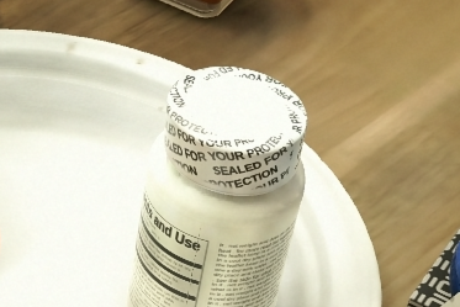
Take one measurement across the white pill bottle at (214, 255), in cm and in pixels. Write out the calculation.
Real span ≈ 4.5 cm
Endpoints: (135, 239), (284, 269)
Span in the image = sqrt((284 - 135)^2 + (269 - 239)^2) = 152 px
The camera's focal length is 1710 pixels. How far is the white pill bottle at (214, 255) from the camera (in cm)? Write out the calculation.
Distance from the camera = focal length * real span / span in the image = 1710 * 4.5 / 152 = 50.6 cm
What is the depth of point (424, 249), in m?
0.576
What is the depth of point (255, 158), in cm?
46.7
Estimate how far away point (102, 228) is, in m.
0.560
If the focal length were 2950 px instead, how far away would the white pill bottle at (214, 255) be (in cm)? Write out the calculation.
Distance from the camera = focal length * real span / span in the image = 2950 * 4.5 / 152 = 87.3 cm
